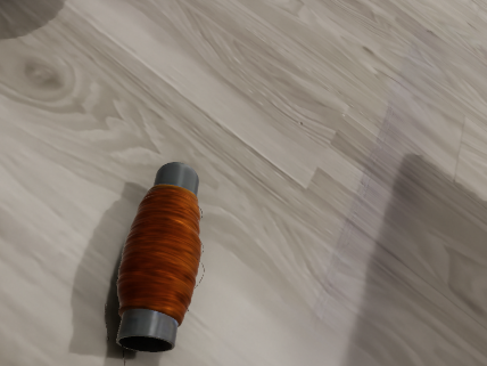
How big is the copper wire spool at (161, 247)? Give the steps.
Real size: about 12.0 cm
Endpoints: (149, 352), (171, 162)
Size in the image = sqrt((171 - 149)^2 + (352 - 162)^2) = 191 px
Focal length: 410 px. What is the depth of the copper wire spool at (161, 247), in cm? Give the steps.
Depth = focal length * real size / size in the image = 410 * 12.0 / 191 = 25.8 cm
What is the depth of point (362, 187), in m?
0.400
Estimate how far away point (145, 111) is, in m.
0.352
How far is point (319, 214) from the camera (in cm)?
35.9
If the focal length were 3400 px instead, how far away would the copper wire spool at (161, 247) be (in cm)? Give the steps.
Depth = focal length * real size / size in the image = 3400 * 12.0 / 191 = 213.6 cm
